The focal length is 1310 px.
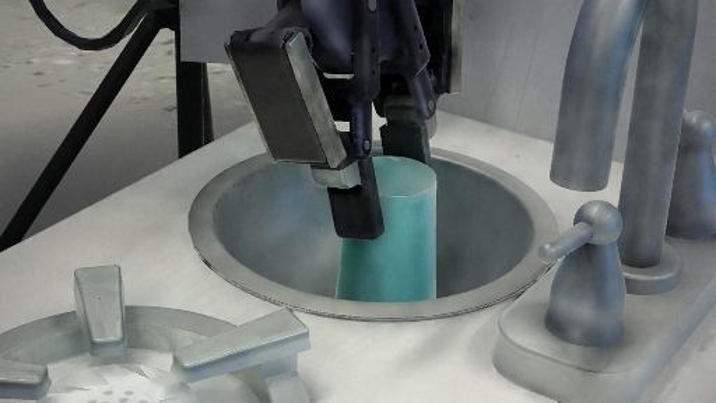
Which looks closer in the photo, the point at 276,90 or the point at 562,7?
the point at 276,90

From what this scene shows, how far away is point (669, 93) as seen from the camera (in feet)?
1.57

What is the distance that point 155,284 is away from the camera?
0.53m

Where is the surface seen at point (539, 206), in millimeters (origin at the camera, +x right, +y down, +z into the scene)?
(83, 2, 599)

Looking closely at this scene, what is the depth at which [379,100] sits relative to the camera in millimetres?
589

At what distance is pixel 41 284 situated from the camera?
528mm

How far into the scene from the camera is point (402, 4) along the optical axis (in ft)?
1.81

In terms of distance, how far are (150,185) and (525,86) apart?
197 mm

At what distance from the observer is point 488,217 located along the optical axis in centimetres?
62.7

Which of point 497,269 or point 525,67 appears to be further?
point 525,67

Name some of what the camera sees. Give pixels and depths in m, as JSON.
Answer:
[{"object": "grey faucet", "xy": [641, 242], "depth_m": 0.508}, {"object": "faucet handle", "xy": [571, 309], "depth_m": 0.472}]

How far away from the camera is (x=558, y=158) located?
1.375ft

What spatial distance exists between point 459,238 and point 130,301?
0.18 meters

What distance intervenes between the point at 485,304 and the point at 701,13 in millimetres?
183

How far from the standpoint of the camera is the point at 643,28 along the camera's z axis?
477 mm

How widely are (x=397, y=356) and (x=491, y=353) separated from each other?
1.41 inches

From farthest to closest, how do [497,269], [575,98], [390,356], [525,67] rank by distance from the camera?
[525,67] > [497,269] > [390,356] > [575,98]

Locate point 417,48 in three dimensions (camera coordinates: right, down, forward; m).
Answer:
(0.026, -0.066, 0.563)
